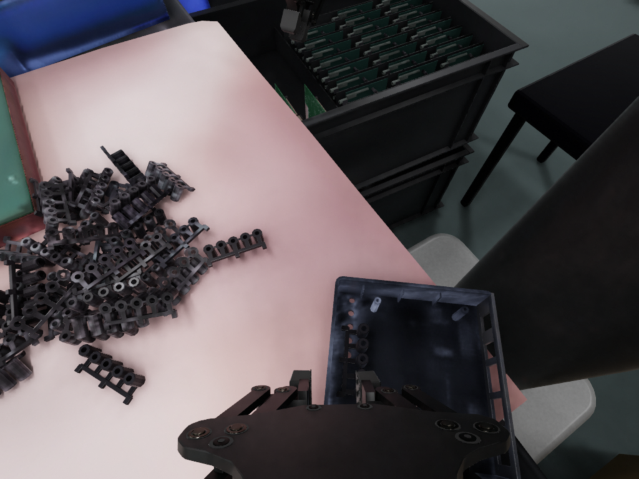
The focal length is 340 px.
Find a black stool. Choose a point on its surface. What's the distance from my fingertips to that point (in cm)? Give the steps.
Where the fingertips would meet: at (333, 385), depth ≈ 16.3 cm
Black stool: at (597, 94), depth ≈ 79.6 cm
Forward = object depth - fingertip depth = 79.6 - 16.3 = 63.3 cm
Right of the fingertips ≈ 65.0 cm
Down from the fingertips ≈ -41.3 cm
Straight-line distance = sqrt(forward^2 + right^2 + down^2) = sqrt(63.3^2 + 65.0^2 + (-41.3)^2) = 99.7 cm
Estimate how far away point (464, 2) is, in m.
0.763
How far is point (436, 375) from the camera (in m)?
0.231
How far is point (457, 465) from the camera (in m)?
0.076
